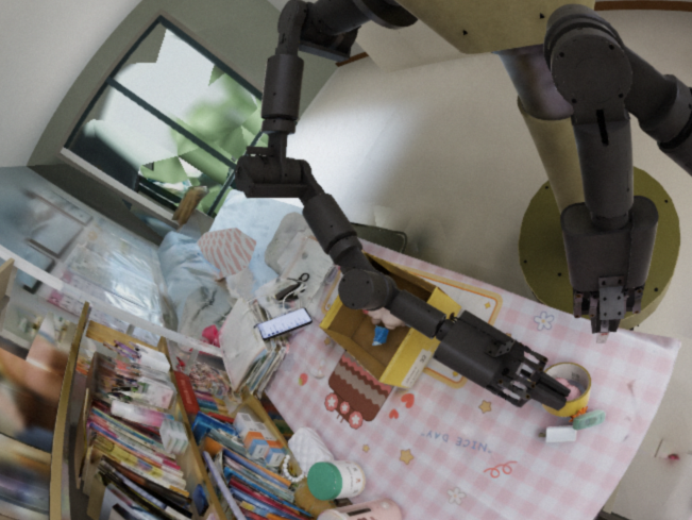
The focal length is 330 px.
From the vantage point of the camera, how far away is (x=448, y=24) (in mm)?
336

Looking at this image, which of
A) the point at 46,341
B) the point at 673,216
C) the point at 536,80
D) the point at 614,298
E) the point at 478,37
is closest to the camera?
the point at 614,298

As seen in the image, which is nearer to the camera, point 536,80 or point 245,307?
point 536,80

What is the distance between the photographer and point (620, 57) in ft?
0.399

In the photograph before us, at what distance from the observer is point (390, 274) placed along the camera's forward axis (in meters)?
0.845

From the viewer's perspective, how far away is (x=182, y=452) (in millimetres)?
562

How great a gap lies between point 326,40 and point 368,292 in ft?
1.643

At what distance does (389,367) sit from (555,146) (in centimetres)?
50.1

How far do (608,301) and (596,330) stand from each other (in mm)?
124

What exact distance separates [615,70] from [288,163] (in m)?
0.530

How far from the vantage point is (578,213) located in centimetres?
24.9

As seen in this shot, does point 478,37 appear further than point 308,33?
No

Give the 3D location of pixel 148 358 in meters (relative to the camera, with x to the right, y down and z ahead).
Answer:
(-0.531, 0.267, 0.746)

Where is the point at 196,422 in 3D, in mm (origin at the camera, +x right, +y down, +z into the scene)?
(-434, 468, 801)

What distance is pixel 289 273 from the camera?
1150mm

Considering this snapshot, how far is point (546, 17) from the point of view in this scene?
0.247 m

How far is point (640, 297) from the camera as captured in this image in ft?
0.849
